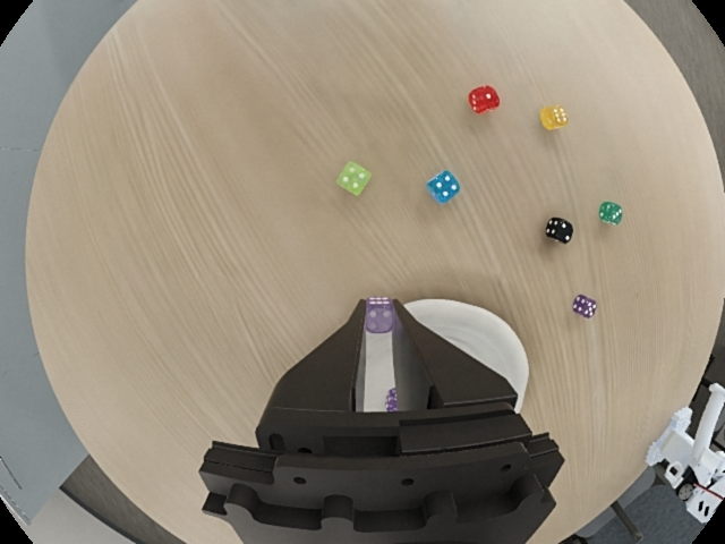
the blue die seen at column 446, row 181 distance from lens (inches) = 5.8
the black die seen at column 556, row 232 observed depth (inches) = 6.0
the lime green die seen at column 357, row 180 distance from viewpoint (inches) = 5.8
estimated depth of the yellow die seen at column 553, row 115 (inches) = 5.4
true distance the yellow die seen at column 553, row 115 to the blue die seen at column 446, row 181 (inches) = 3.5
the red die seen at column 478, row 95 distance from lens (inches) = 5.4
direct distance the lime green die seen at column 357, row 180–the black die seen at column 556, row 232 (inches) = 4.9
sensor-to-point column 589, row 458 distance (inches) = 8.8
